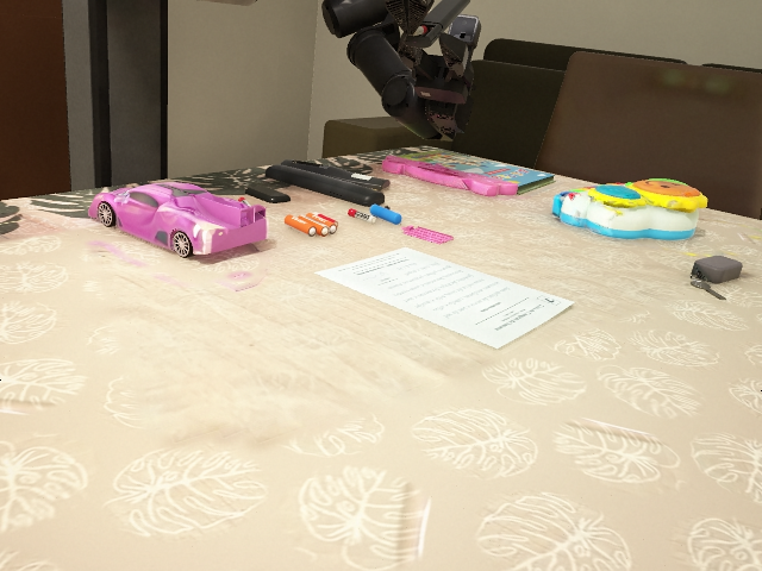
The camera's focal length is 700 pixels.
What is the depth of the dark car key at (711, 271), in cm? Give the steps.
Real size: about 4.6 cm
Edges: (694, 263), (729, 280)
Size in pixels = sqrt((729 - 694)^2 + (280 - 263)^2) = 39 px
Distance = focal length * real size / size in pixels = 700 * 4.6 / 39 = 82.6 cm
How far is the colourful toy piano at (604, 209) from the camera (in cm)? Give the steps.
Real size: about 20.0 cm
Edges: (552, 209), (697, 209)
Size in pixels = 697 - 552 = 145 px
Distance = focal length * real size / size in pixels = 700 * 20.0 / 145 = 96.6 cm
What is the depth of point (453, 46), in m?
0.958
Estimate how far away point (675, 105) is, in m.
1.448
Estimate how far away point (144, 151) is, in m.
1.244
